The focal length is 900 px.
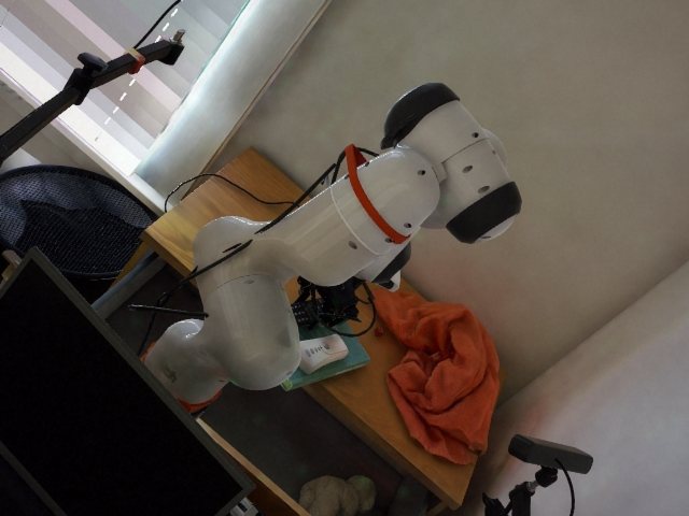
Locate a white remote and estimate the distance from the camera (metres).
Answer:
(335, 350), 1.717 metres

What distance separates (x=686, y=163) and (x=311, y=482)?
985mm

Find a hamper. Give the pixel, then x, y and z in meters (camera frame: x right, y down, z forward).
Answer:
[84, 286], at (-0.568, 0.062, 1.972)

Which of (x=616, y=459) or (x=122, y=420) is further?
(x=616, y=459)

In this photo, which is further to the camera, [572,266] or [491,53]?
[572,266]

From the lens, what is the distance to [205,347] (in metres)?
1.155

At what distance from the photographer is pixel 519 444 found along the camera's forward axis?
3.912ft

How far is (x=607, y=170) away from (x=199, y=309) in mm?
921

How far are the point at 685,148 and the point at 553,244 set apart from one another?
1.127ft

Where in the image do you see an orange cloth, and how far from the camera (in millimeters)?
[427,391], 1806 millimeters

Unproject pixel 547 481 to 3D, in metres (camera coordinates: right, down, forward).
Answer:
(0.281, 0.309, 1.249)

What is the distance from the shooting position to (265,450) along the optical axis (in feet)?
6.061

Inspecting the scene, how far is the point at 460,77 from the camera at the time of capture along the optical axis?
1.881 metres

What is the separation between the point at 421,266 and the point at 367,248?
3.398 ft

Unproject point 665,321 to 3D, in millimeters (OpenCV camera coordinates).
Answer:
(623, 124, 1751)

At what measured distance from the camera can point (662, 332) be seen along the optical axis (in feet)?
5.659

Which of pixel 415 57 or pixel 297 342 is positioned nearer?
pixel 297 342

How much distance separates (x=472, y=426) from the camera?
1.819 meters

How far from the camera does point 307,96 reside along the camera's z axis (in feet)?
6.622

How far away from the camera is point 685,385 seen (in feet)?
4.870
